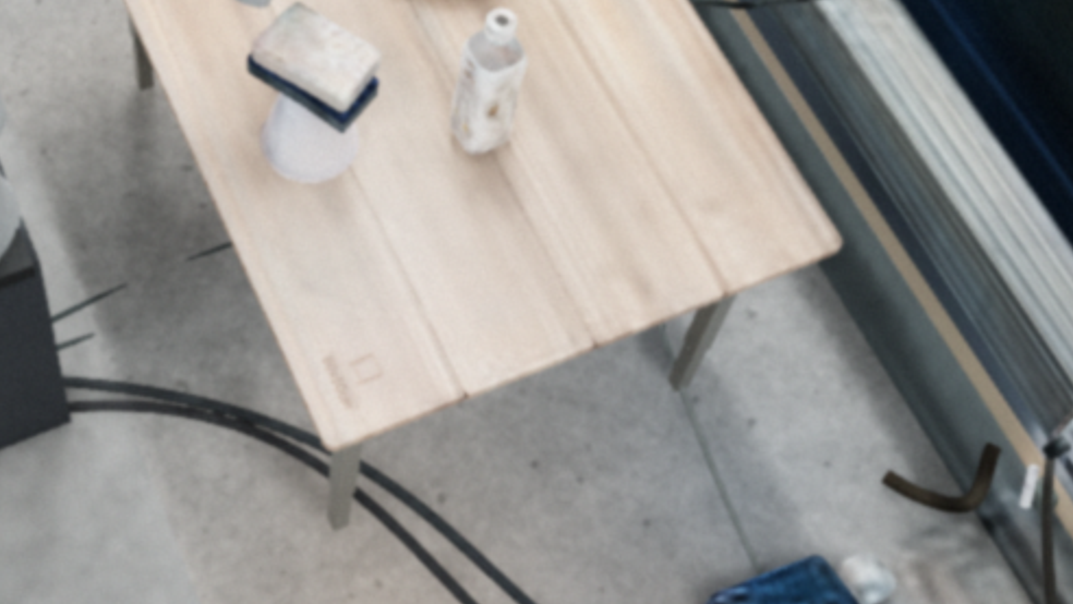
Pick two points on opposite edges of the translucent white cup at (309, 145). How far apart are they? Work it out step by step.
Actual span ≈ 10.5 cm
Edge pixels: (262, 125), (350, 164)
Span in the image = √((350 - 262)² + (164 - 125)²) = 96 px
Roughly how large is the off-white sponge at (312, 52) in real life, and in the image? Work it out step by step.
Actual span ≈ 11.8 cm
Edge pixels: (268, 26), (366, 85)
Span in the image = √((366 - 268)² + (85 - 26)²) = 114 px
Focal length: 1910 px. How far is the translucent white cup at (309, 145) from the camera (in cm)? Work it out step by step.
Distance from the camera = focal length × actual span / span in the image = 1910 × 10.5 / 96 = 208.9 cm
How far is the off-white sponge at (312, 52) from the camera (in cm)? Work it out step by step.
Distance from the camera = focal length × actual span / span in the image = 1910 × 11.8 / 114 = 197.7 cm
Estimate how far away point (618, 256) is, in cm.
201.4
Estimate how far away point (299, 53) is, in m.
1.945
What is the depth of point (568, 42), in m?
2.161
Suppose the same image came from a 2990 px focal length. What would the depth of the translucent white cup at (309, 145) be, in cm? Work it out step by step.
Distance from the camera = focal length × actual span / span in the image = 2990 × 10.5 / 96 = 327.0 cm
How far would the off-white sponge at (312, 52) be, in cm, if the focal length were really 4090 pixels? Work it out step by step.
Distance from the camera = focal length × actual span / span in the image = 4090 × 11.8 / 114 = 423.4 cm
